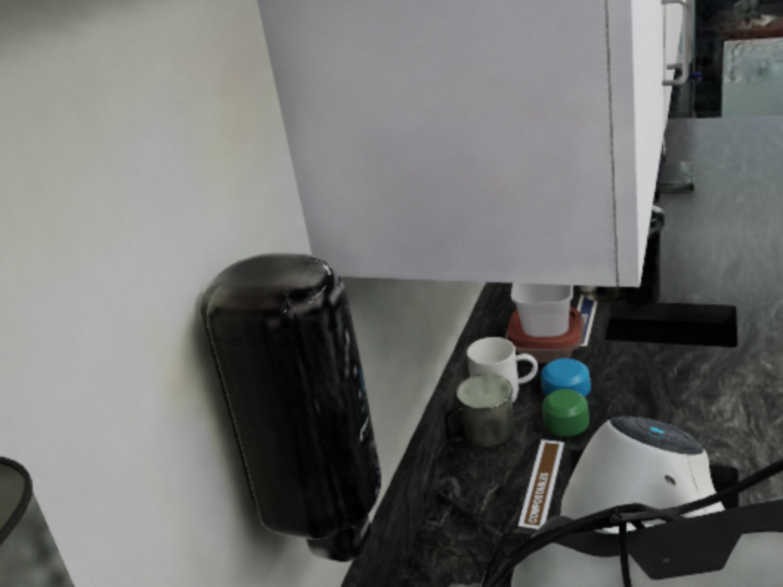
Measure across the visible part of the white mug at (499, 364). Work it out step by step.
Actual size ≈ 11.3 cm
Edge pixels: (468, 346), (528, 381)
Apparent size = √((528 - 468)² + (381 - 346)²) = 69 px
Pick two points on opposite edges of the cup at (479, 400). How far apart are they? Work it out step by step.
Actual size ≈ 11.1 cm
Edge pixels: (479, 374), (479, 445)
Apparent size = 445 - 374 = 71 px
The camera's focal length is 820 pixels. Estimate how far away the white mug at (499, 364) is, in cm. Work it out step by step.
Distance from the camera = focal length × actual size / apparent size = 820 × 11.3 / 69 = 134.3 cm
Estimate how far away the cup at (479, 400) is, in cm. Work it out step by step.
Distance from the camera = focal length × actual size / apparent size = 820 × 11.1 / 71 = 128.2 cm
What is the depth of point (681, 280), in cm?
163.2
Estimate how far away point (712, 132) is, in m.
2.324
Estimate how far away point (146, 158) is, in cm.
61.0
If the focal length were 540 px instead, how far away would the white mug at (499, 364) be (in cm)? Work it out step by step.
Distance from the camera = focal length × actual size / apparent size = 540 × 11.3 / 69 = 88.4 cm
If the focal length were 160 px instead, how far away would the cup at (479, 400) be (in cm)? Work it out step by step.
Distance from the camera = focal length × actual size / apparent size = 160 × 11.1 / 71 = 25.0 cm
